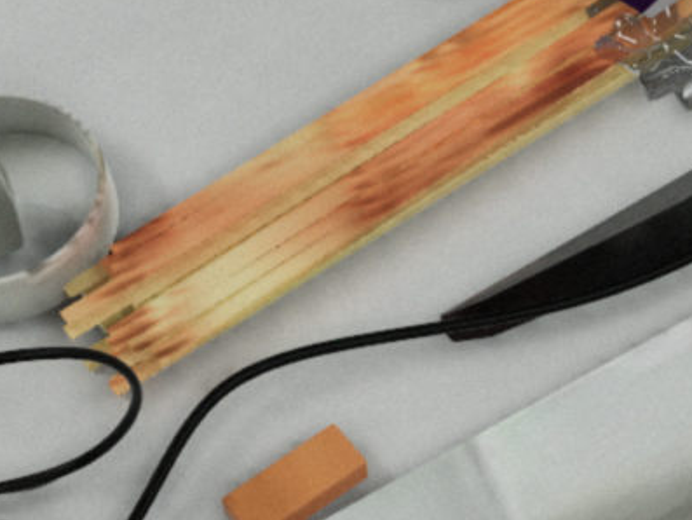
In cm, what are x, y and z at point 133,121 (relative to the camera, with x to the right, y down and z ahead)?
(-8.9, -5.8, 108.2)

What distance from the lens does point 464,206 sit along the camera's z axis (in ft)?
3.434

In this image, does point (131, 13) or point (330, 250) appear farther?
point (131, 13)

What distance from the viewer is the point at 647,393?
0.981 meters

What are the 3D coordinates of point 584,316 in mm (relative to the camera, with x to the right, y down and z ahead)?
(94, 22, 1014)

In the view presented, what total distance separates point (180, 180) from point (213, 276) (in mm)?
65

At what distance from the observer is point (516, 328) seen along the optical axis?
1.013 meters

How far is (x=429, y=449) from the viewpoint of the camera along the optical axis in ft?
3.235

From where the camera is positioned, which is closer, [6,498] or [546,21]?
[6,498]

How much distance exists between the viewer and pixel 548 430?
97.5 centimetres

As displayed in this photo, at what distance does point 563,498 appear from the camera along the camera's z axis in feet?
3.146

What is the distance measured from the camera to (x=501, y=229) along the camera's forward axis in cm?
103.9

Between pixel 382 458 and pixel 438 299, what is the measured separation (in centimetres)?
7.5

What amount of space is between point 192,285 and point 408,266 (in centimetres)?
8.8

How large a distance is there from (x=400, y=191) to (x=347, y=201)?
0.021 metres

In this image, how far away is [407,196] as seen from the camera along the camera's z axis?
3.373 ft

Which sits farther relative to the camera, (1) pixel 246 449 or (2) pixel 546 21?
(2) pixel 546 21
